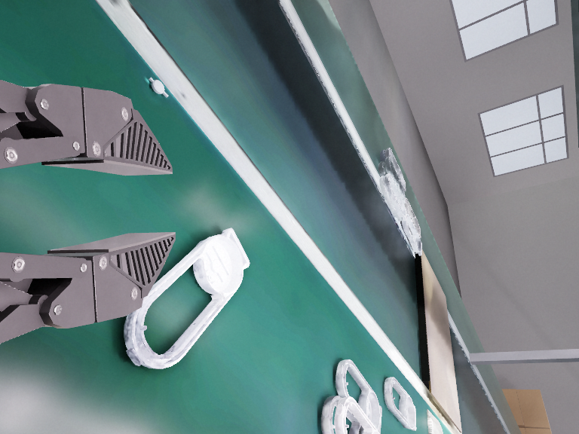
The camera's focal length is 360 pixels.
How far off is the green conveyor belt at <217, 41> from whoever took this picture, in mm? around 503 mm
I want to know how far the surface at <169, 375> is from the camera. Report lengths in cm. around 31.2 cm
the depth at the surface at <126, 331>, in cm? around 27.9 cm
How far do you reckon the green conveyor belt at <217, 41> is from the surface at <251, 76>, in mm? around 77 mm
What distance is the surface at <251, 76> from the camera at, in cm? around 56.2 cm
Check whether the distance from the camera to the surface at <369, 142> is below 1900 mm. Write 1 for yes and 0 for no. 1
